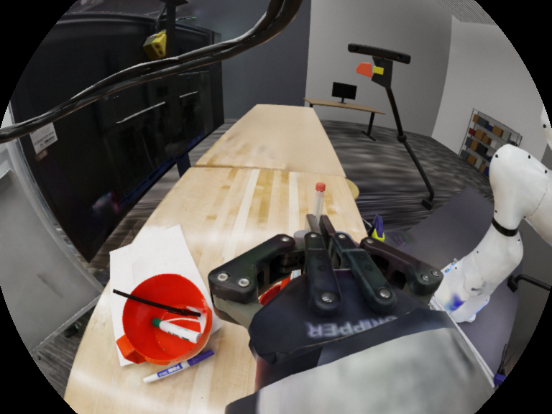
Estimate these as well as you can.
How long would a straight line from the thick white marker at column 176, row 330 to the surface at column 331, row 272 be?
265 millimetres

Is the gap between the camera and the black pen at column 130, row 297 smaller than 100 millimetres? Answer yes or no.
No

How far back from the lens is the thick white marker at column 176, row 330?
221 millimetres

